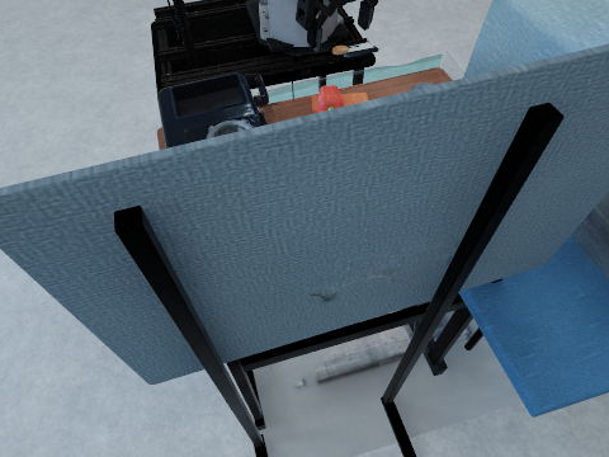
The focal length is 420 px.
In this photo, of the surface at x=170, y=111 and the surface at x=566, y=194, the more distant one is the surface at x=170, y=111.
In this photo, of the surface at x=227, y=321 and the surface at x=58, y=191, the more distant one is the surface at x=227, y=321.
In this photo, of the surface at x=428, y=202 and the surface at x=336, y=146, the more distant one is the surface at x=428, y=202.
The camera's distance to the surface at x=386, y=113 comes out to 33.9 cm.
The Euclidean distance from the surface at x=227, y=321 to the surface at x=170, y=111 measures 41.9 cm.
